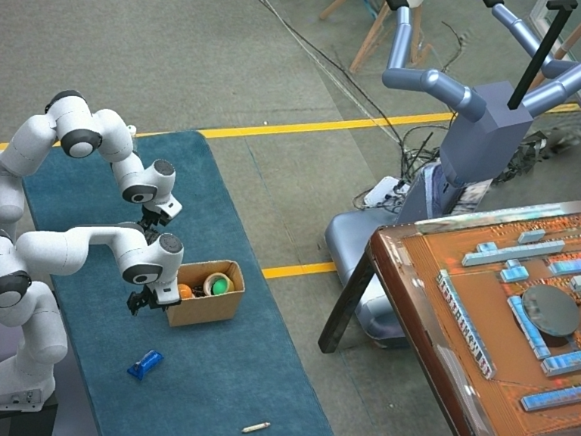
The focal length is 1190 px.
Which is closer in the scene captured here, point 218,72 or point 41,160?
point 41,160

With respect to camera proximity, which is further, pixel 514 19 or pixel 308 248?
pixel 308 248

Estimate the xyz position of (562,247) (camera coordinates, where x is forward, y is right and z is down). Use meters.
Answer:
(4.517, 1.035, 0.111)

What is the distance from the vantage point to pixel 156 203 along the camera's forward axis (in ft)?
12.590

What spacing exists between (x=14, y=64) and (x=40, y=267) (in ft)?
8.677

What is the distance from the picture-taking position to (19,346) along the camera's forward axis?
11.101 feet

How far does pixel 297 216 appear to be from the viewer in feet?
17.470

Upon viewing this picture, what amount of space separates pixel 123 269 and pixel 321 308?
6.264 feet

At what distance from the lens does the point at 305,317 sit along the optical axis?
497.8cm

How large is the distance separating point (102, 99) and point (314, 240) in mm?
1184

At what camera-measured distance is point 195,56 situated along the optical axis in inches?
228.74

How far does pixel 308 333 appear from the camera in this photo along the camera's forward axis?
4.930m

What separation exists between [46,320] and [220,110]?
8.202ft

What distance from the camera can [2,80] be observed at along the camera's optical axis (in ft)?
17.648

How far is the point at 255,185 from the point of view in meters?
5.374

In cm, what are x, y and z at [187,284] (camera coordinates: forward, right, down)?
(392.1, -34.1, 22.1)

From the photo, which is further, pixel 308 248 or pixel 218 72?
pixel 218 72
